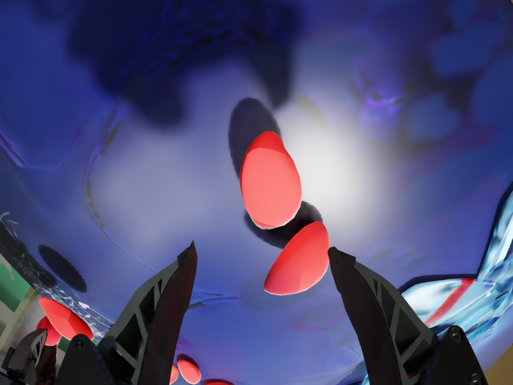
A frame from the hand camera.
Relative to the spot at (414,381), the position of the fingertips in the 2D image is higher.
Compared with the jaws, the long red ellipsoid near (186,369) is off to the left.
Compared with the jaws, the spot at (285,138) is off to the right.
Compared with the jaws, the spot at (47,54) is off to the left.
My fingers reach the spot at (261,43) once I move 0 cm to the left, 10 cm up and 9 cm forward.
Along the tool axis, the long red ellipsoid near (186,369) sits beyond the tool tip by 6 cm.
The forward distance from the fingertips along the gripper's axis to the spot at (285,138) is 9 cm.
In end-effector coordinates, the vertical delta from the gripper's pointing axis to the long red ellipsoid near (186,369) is 36 cm down.
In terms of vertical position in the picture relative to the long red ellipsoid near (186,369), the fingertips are further up.
